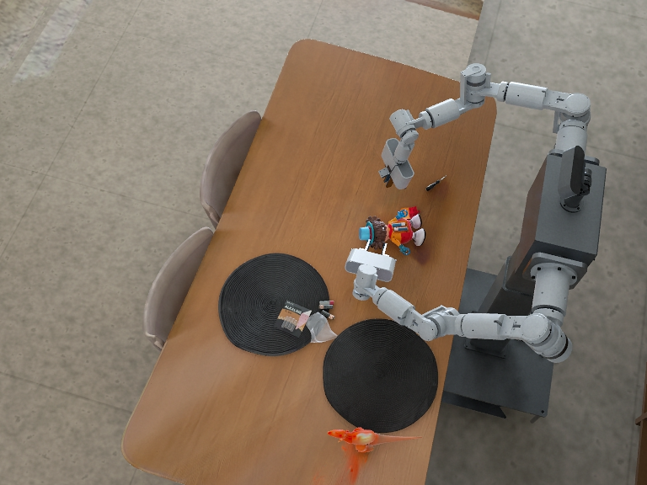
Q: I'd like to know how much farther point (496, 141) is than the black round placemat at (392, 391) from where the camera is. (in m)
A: 1.45
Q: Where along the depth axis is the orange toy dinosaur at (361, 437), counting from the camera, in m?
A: 2.33
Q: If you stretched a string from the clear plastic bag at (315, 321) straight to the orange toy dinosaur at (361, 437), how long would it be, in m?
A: 0.46
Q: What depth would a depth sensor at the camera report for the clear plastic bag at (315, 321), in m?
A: 2.61
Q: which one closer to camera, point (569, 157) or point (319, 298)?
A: point (569, 157)
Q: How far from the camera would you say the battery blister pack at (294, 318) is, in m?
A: 2.62
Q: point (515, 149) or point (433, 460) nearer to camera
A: point (433, 460)
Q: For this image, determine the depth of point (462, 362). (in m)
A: 3.10
